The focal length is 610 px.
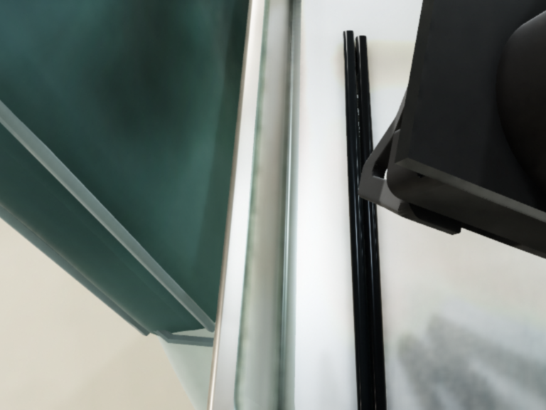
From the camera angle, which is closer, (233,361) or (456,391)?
(233,361)

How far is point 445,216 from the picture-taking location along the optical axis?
7.13 inches

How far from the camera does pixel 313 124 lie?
14.56 inches

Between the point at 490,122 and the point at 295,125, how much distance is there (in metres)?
0.221

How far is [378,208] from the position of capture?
0.326 m

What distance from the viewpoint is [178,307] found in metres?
0.291

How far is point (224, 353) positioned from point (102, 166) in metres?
0.080

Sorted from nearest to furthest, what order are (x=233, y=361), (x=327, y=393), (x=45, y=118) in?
(x=45, y=118) → (x=233, y=361) → (x=327, y=393)

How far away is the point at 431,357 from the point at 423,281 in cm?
3.9

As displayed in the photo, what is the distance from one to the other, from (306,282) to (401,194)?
0.142 m

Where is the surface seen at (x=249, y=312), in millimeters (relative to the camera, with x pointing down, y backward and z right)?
(41, -235, -9)

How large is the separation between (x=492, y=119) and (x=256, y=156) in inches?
5.46

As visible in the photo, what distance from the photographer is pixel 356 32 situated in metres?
0.418

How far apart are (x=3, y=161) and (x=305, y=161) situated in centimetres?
18.3

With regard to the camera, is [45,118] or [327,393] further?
[327,393]

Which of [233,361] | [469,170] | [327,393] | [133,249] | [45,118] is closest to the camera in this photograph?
[469,170]

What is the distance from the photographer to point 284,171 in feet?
1.134

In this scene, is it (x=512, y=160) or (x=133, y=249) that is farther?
(x=133, y=249)

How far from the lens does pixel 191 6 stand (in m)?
0.317

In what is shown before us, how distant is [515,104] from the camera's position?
152 millimetres

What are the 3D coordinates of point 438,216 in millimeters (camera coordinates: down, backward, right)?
(3, -180, 49)

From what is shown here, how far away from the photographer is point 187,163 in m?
0.285

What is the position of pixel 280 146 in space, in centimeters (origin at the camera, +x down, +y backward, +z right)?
(-3.3, -34.6, 0.4)
